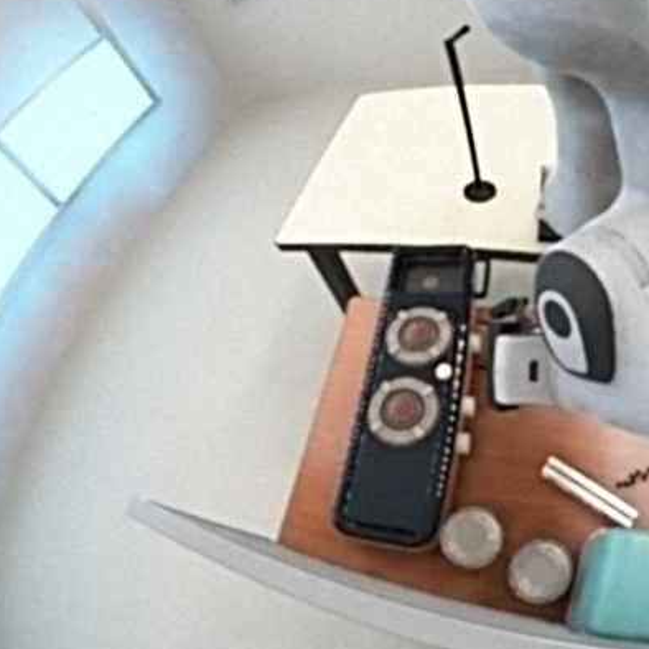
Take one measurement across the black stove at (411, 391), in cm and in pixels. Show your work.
Real size ≈ 15.3 cm
Opposite edges: (362, 380), (474, 407)
Size in pixels = √((474 − 362)² + (407 − 380)²) = 115 px
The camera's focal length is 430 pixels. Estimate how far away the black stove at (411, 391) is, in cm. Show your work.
Depth = focal length × real size / size in pixels = 430 × 15.3 / 115 = 57.2 cm
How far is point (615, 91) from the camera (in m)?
0.21
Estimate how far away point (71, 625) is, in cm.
142.9
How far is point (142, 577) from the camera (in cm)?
143.2
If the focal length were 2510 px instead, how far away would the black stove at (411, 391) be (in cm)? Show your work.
Depth = focal length × real size / size in pixels = 2510 × 15.3 / 115 = 333.9 cm
